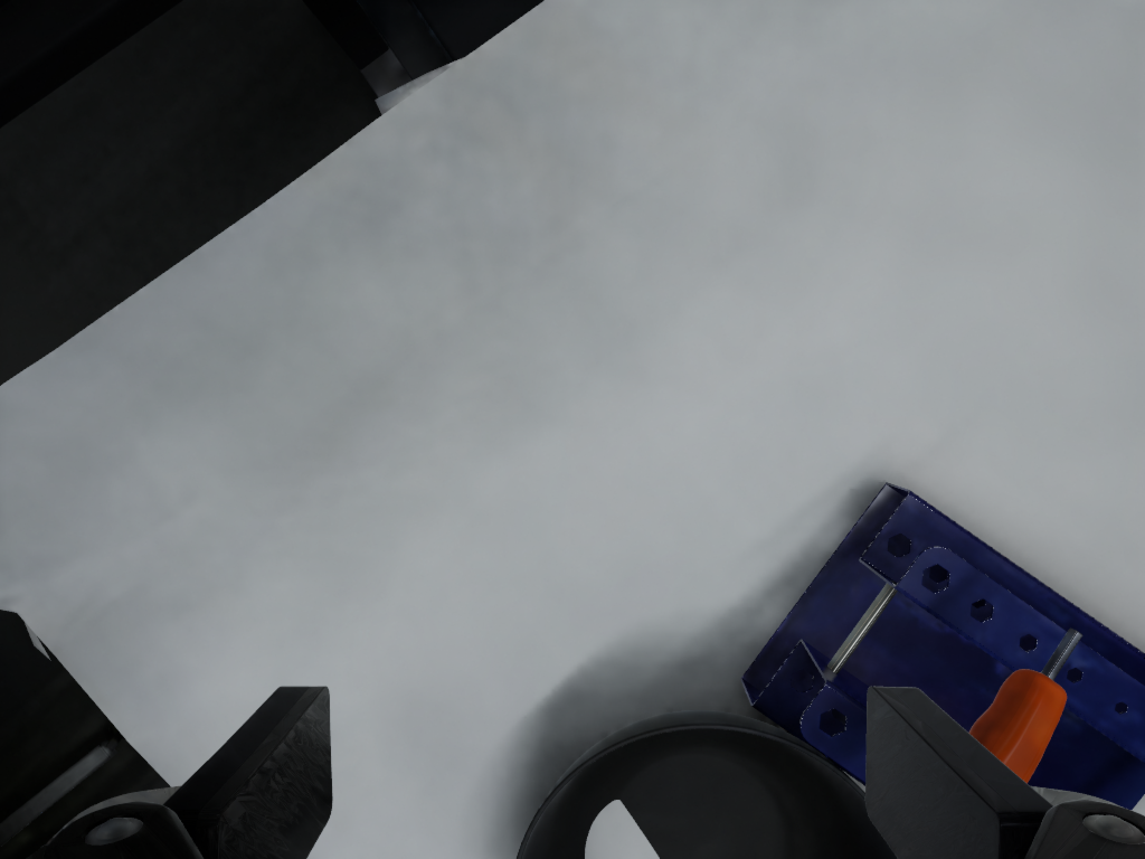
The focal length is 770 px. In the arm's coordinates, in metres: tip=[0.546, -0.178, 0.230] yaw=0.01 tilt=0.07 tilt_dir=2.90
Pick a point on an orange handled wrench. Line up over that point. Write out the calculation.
Orange handled wrench: pixel (1006, 735)
Where the gripper would land: (613, 501)
Gap right in the image ≈ 0.123 m
Gap up in the image ≈ -0.051 m
Image right, in the arm's axes = (cos(yaw), sin(yaw)) = (cos(0.01), sin(0.01)) = (1.000, 0.010)
Image up, in the arm's axes = (-sin(yaw), cos(yaw)) = (-0.010, 1.000)
Move = gap right * image right + gap up * image up = 0.123 * (1.000, 0.010) + (-0.051) * (-0.010, 1.000) = (0.124, -0.050) m
Goal = tip + move = (0.546, -0.178) + (0.124, -0.050) = (0.670, -0.228) m
Distance to move = sqrt(0.124^2 + (-0.050)^2) = 0.134 m
Lined up before moving (within 0.02 m)? 0.134 >= 0.02, so no
